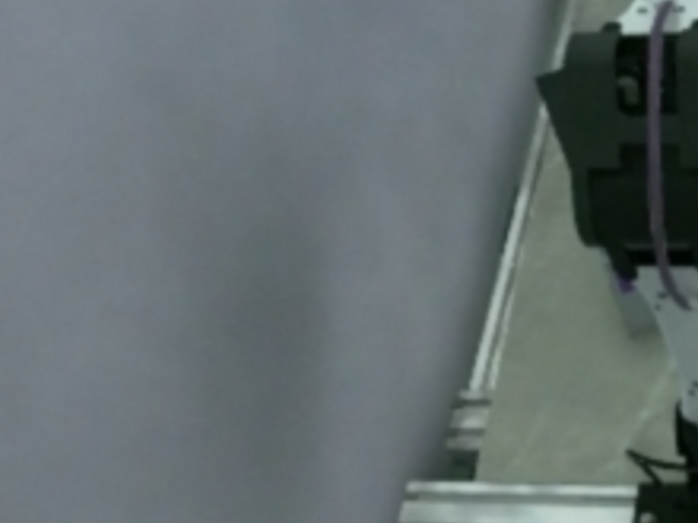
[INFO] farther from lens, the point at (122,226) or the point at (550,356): point at (550,356)
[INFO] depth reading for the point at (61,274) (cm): 93.5
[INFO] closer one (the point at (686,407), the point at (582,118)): point at (582,118)
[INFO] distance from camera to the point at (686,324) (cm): 100.6
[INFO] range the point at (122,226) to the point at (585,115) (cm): 27.3
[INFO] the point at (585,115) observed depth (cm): 92.4
